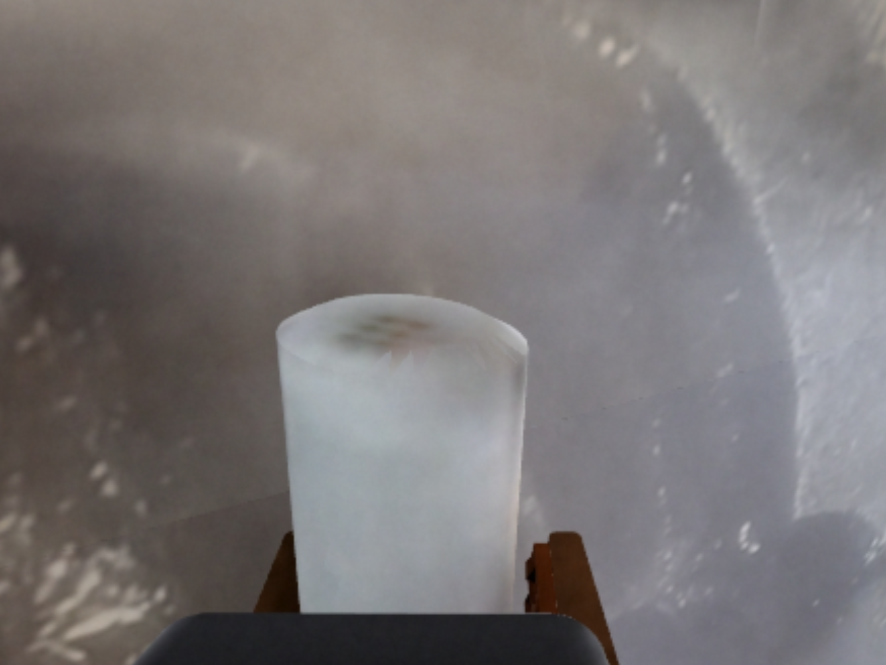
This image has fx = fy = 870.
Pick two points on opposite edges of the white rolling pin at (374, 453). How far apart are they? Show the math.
Actual size ≈ 2.4 cm
Edge pixels: (288, 453), (520, 453)
Size in pixels = 520 - 288 = 232 px
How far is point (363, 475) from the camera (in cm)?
8.4
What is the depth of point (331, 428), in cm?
8.4
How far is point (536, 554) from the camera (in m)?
0.113
